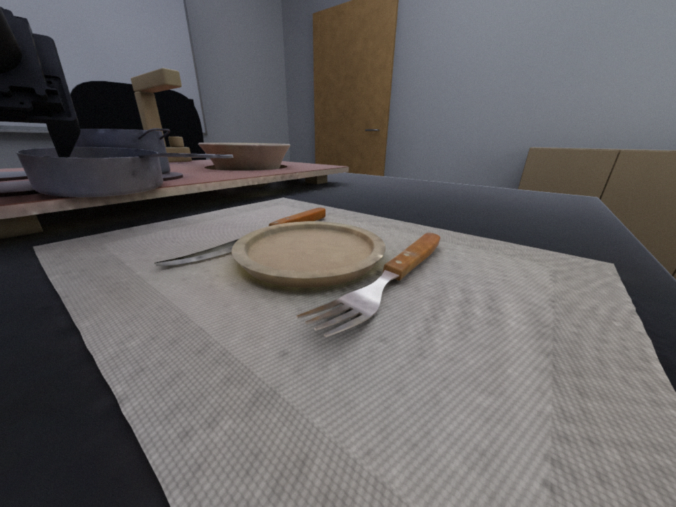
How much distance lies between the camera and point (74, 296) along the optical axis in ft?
0.56

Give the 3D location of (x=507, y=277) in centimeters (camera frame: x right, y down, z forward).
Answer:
(13.3, 1.9, 20.4)

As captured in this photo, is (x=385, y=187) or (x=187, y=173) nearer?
(x=187, y=173)

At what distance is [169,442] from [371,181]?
0.68 meters

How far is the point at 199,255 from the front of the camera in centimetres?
22.4

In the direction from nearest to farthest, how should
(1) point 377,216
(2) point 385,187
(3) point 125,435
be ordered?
(3) point 125,435 → (1) point 377,216 → (2) point 385,187

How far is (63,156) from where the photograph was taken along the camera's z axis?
263mm

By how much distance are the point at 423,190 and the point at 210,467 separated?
23.01 inches

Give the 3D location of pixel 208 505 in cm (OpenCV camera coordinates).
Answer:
(-3.7, 7.2, 7.4)

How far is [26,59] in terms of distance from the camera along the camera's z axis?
0.704ft

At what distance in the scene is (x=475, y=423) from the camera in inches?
3.83

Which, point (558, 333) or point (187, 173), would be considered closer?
point (558, 333)

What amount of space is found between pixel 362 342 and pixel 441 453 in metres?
0.06

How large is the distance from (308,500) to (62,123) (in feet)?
1.11

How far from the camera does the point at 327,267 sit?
0.653 feet

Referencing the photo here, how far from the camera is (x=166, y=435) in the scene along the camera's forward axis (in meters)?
0.09

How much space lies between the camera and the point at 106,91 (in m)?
0.99
